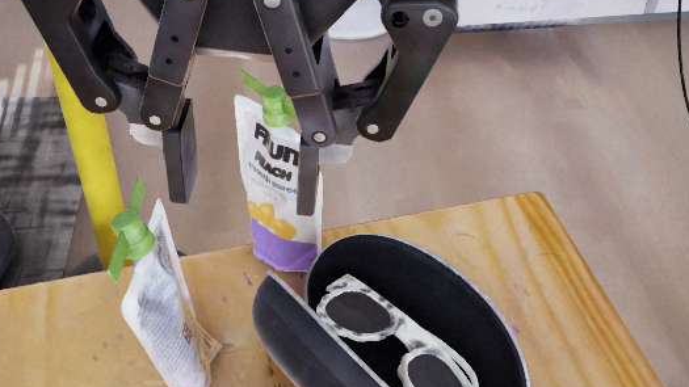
**Can you estimate how far the white spotted sunglasses at (357,308) is from the drink pouch at (152,284)? No need to be exact.**
13 cm

**how far is point (559,371) from point (229,273) in real life
No need to be exact.**
22 cm

**I need to know: is the drink pouch at (152,284) nearer the camera than point (260,201) is?**
yep

**What's the distance from my viewpoint to the white spotted sunglasses at (357,308)? No need to be exact.**
48 cm

**In this picture, how far from the camera is point (229,273)? No need to be exact.**
55 cm

